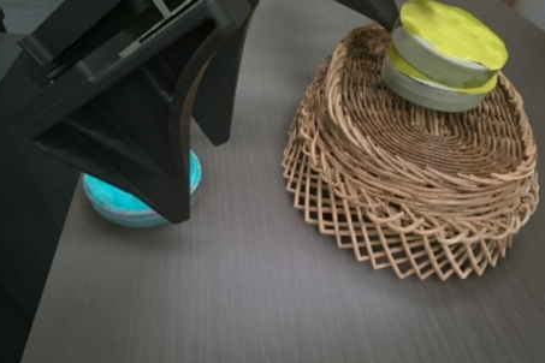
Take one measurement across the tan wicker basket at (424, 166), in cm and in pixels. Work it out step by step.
True span ≈ 20.5 cm
Edge pixels: (296, 114), (536, 207)
Span in pixels = √((536 - 296)² + (207 - 114)²) = 257 px
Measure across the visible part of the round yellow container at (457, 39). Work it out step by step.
True span ≈ 8.3 cm
Edge pixels: (397, 19), (498, 70)
Span in pixels = √((498 - 397)² + (70 - 19)²) = 113 px
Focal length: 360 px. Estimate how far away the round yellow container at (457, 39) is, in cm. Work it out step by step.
Distance from the camera = focal length · true span / span in pixels = 360 · 8.3 / 113 = 26.4 cm
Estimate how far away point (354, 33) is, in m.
0.363
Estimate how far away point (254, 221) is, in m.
0.287
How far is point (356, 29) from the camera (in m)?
0.372
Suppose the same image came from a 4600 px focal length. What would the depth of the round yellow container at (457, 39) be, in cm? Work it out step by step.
Distance from the camera = focal length · true span / span in pixels = 4600 · 8.3 / 113 = 337.9 cm
